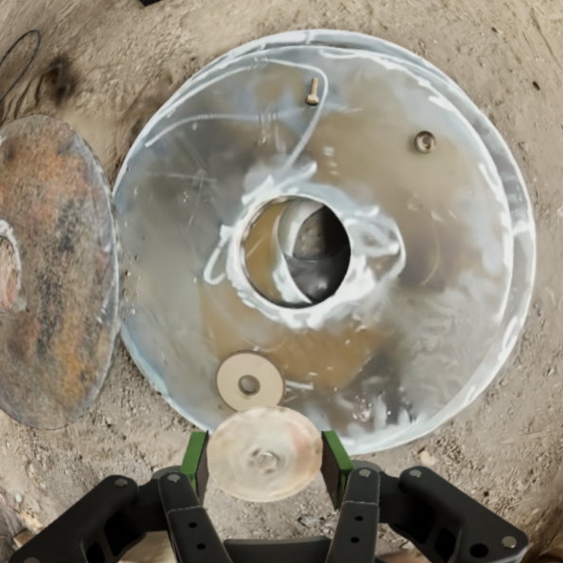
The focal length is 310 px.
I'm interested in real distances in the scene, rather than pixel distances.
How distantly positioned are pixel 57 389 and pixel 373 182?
34.8 centimetres

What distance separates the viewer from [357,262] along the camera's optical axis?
0.23 meters

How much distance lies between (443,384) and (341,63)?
11.05 inches

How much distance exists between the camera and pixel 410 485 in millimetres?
87

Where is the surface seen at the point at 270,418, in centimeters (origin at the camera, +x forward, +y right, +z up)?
(13.0, -0.4, -6.2)

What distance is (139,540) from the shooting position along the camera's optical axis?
3.00 inches

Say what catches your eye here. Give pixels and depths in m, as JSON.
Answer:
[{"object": "round beige disc", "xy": [265, 422], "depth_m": 0.130}, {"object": "washer", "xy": [240, 361], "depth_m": 0.249}, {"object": "rusty metal disc", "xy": [70, 316], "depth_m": 0.230}]

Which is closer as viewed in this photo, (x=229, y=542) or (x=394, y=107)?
(x=229, y=542)

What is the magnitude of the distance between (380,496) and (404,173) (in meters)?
0.21

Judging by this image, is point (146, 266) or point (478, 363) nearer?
point (478, 363)

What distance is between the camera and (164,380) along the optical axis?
0.885 ft

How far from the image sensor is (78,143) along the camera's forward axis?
0.22 metres

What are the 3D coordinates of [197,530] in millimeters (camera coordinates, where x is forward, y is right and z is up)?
(62, -20, -67)

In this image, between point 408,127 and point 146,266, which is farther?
point 146,266

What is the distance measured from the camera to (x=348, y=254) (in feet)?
0.82

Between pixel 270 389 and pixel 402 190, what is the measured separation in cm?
19.1

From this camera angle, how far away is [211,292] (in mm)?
251

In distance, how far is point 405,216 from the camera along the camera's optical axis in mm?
220
